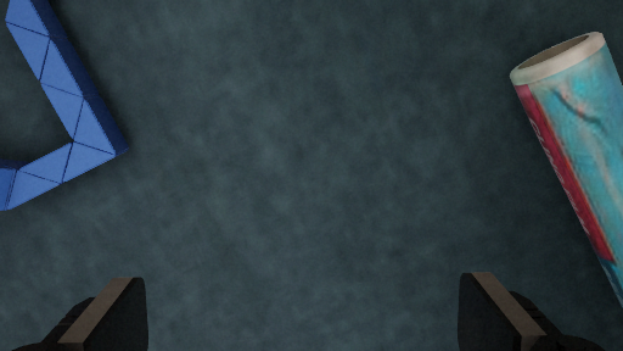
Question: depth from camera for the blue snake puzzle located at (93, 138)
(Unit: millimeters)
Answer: 302 millimetres

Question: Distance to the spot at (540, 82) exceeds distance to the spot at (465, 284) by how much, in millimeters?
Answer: 141 millimetres

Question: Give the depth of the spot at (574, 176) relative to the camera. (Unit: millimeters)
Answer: 299 millimetres

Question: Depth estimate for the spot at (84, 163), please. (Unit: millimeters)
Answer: 305 millimetres

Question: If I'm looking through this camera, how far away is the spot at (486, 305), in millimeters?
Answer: 127 millimetres

